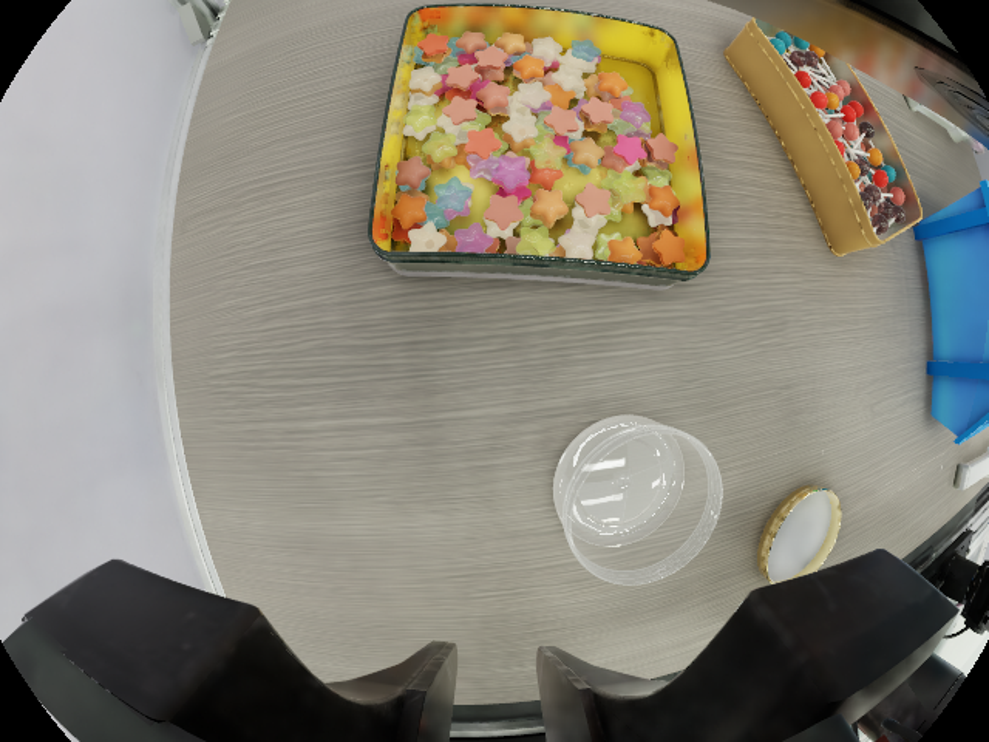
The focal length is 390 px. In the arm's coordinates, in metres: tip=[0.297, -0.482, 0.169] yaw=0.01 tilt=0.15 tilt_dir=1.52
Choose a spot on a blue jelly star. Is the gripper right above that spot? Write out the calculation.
Blue jelly star: at (450, 198)
Where the gripper would land: (493, 511)
Gap right in the image ≈ -0.023 m
Gap up in the image ≈ 0.172 m
Image right, in the arm's axes = (cos(yaw), sin(yaw)) = (cos(0.01), sin(0.01)) = (1.000, 0.010)
Image up, in the arm's axes = (-sin(yaw), cos(yaw)) = (-0.010, 1.000)
Move = gap right × image right + gap up × image up = -0.023 × (1.000, 0.010) + 0.172 × (-0.010, 1.000) = (-0.025, 0.172) m
New position = tip + move = (0.297, -0.482) + (-0.025, 0.172) = (0.272, -0.310) m
Distance to move = √((-0.025)² + 0.172²) = 0.174 m
Lined up (within 0.02 m)? 0.174 ≥ 0.02, so no
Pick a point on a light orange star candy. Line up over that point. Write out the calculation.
Light orange star candy: at (550, 211)
Where the gripper would land: (493, 511)
Gap right in the image ≈ 0.030 m
Gap up in the image ≈ 0.166 m
Image right, in the arm's axes = (cos(yaw), sin(yaw)) = (cos(0.01), sin(0.01)) = (1.000, 0.010)
Image up, in the arm's axes = (-sin(yaw), cos(yaw)) = (-0.010, 1.000)
Move = gap right × image right + gap up × image up = 0.030 × (1.000, 0.010) + 0.166 × (-0.010, 1.000) = (0.028, 0.166) m
New position = tip + move = (0.297, -0.482) + (0.028, 0.166) = (0.325, -0.316) m
Distance to move = √(0.028² + 0.166²) = 0.168 m
Lined up before moving (within 0.02 m)? 0.168 ≥ 0.02, so no
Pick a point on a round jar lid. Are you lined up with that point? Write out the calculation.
Round jar lid: at (807, 534)
Where the gripper would land: (493, 511)
Gap right in the image ≈ 0.249 m
Gap up in the image ≈ -0.048 m
Image right, in the arm's axes = (cos(yaw), sin(yaw)) = (cos(0.01), sin(0.01)) = (1.000, 0.010)
Image up, in the arm's axes = (-sin(yaw), cos(yaw)) = (-0.010, 1.000)
Move = gap right × image right + gap up × image up = 0.249 × (1.000, 0.010) + (-0.048) × (-0.010, 1.000) = (0.249, -0.046) m
New position = tip + move = (0.297, -0.482) + (0.249, -0.046) = (0.546, -0.528) m
Distance to move = √(0.249² + (-0.046)²) = 0.253 m
Lined up (within 0.02 m)? 0.253 ≥ 0.02, so no
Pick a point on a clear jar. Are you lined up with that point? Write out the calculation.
Clear jar: at (657, 484)
Where the gripper would land: (493, 511)
Gap right in the image ≈ 0.098 m
Gap up in the image ≈ 0.013 m
Image right, in the arm's axes = (cos(yaw), sin(yaw)) = (cos(0.01), sin(0.01)) = (1.000, 0.010)
Image up, in the arm's axes = (-sin(yaw), cos(yaw)) = (-0.010, 1.000)
Move = gap right × image right + gap up × image up = 0.098 × (1.000, 0.010) + 0.013 × (-0.010, 1.000) = (0.098, 0.014) m
New position = tip + move = (0.297, -0.482) + (0.098, 0.014) = (0.395, -0.468) m
Distance to move = √(0.098² + 0.014²) = 0.099 m
Lined up (within 0.02 m)? 0.099 ≥ 0.02, so no
